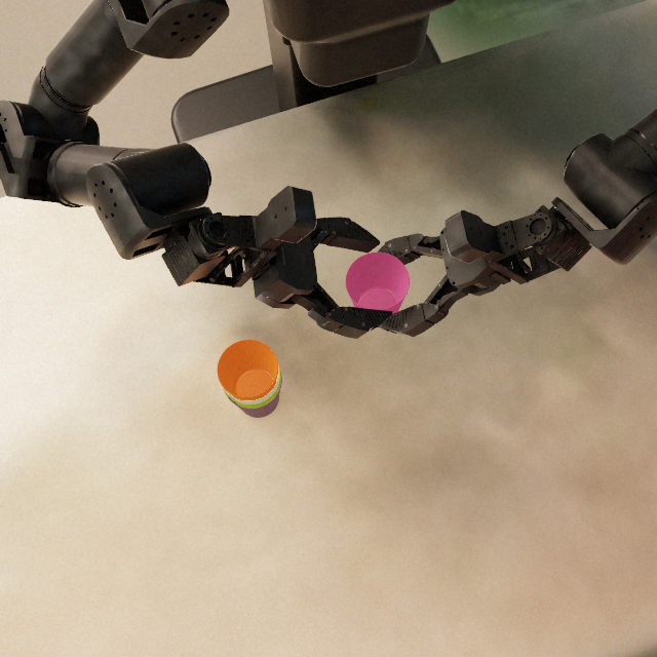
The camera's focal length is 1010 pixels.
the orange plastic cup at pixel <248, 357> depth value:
4.5 ft
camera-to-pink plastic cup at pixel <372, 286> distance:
4.4 ft
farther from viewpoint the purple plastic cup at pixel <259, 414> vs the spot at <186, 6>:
the purple plastic cup at pixel <259, 414>
